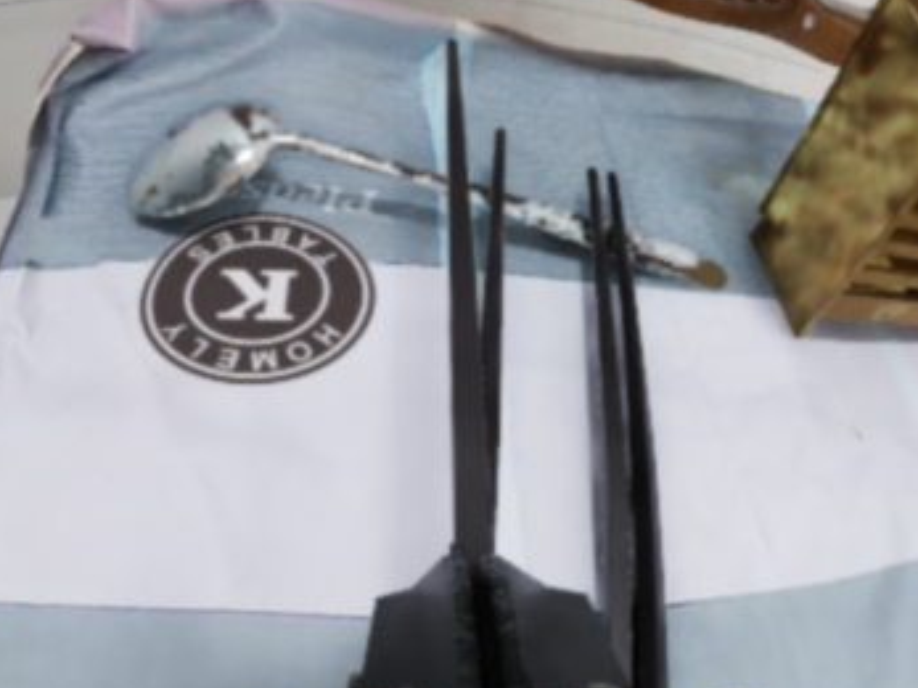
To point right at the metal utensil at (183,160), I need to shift 9.9 centimetres to the left and 10.3 centimetres up.
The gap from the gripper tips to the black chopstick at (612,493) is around 8.4 centimetres.
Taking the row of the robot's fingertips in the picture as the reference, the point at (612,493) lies above it.
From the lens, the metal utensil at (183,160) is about 23.1 centimetres away.
